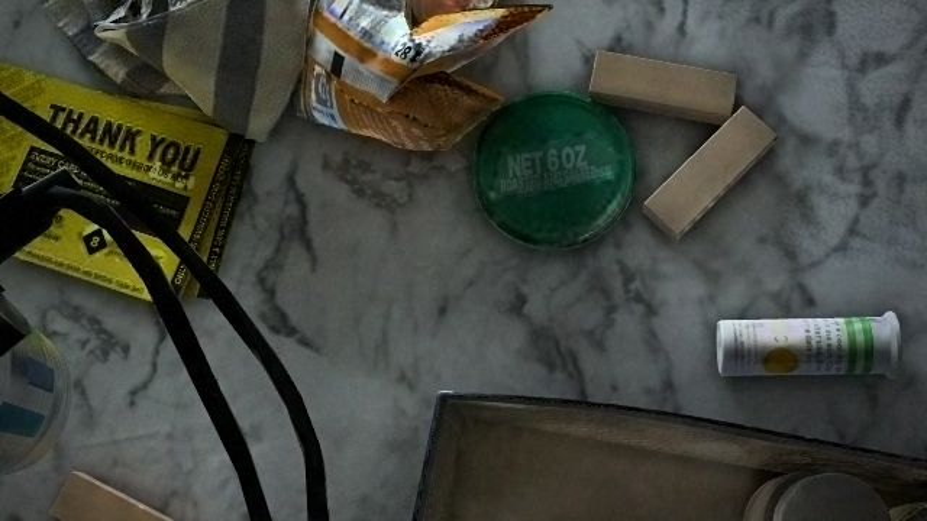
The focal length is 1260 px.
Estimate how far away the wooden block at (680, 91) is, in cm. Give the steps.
Actual size ≈ 7.6 cm
Endpoints: (592, 75), (734, 101)
Apparent size = sqrt((734 - 592)^2 + (101 - 75)^2) = 144 px
Depth = focal length * actual size / apparent size = 1260 * 7.6 / 144 = 66.5 cm
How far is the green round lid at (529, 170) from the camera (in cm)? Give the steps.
Actual size ≈ 8.7 cm
Endpoints: (472, 170), (635, 170)
Apparent size = 635 - 472 = 163 px
Depth = focal length * actual size / apparent size = 1260 * 8.7 / 163 = 67.3 cm
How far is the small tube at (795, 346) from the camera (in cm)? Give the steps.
Actual size ≈ 7.5 cm
Endpoints: (717, 348), (873, 345)
Apparent size = sqrt((873 - 717)^2 + (348 - 345)^2) = 156 px
Depth = focal length * actual size / apparent size = 1260 * 7.5 / 156 = 60.6 cm
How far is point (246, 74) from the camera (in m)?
0.656
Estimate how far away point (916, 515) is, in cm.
56.4
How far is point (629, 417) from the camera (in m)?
0.555
